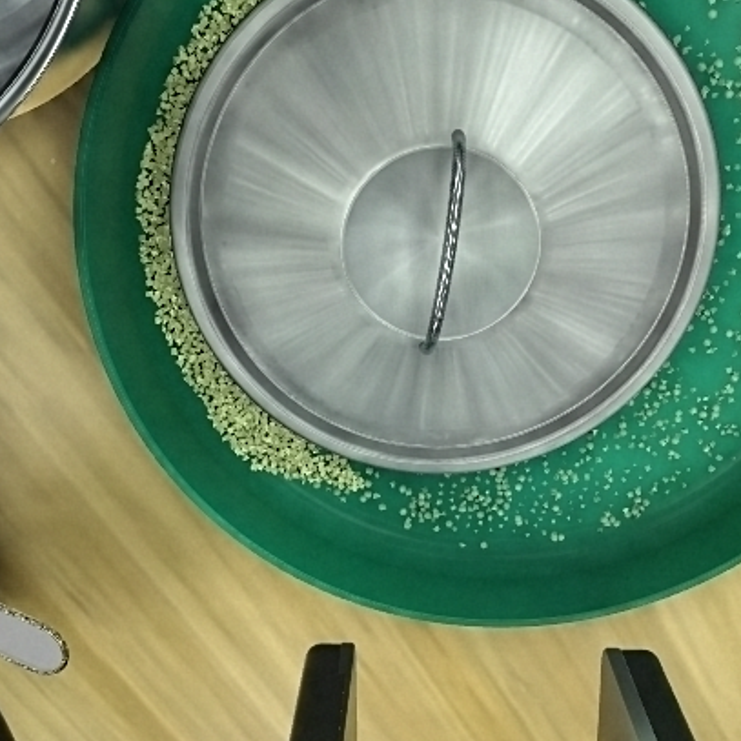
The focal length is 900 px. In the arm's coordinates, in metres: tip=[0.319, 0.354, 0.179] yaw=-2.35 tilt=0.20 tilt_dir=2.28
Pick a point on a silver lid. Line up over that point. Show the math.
Silver lid: at (521, 206)
Going straight down, the gripper lands at: (457, 387)
Offset right in the picture ≈ 0.013 m
Offset up in the picture ≈ 0.044 m
Picture right, in the arm's axes = (cos(yaw), sin(yaw)) = (cos(-2.35), sin(-2.35)) = (-0.703, -0.711)
Picture up, in the arm's axes = (-sin(yaw), cos(yaw)) = (0.711, -0.703)
Move = offset right · picture right + offset up · picture up = 0.013 · (-0.703, -0.711) + 0.044 · (0.711, -0.703) = (0.022, -0.040) m
Target = tip + move = (0.319, 0.354) + (0.022, -0.040) = (0.341, 0.314) m
Length of the move = √(0.022² + (-0.040)²) = 0.046 m
Lined up to begin with (within 0.02 m)? 0.046 ≥ 0.02, so no
